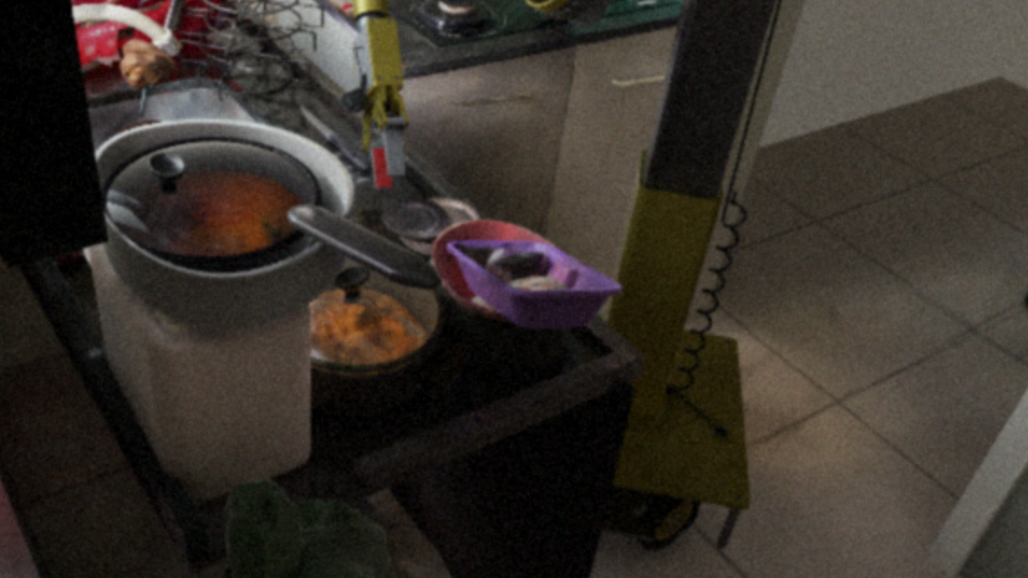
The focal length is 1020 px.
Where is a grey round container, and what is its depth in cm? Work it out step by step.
Position in the image: (205, 311)
Endpoints: (112, 266), (323, 291)
Size in pixels = √((323 − 112)² + (291 − 266)²) = 212 px
Actual size ≈ 18.2 cm
Distance = focal length × actual size / size in pixels = 1020 × 18.2 / 212 = 87.6 cm
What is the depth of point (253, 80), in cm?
165.9
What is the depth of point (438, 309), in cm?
113.1
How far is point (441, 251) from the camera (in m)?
1.18
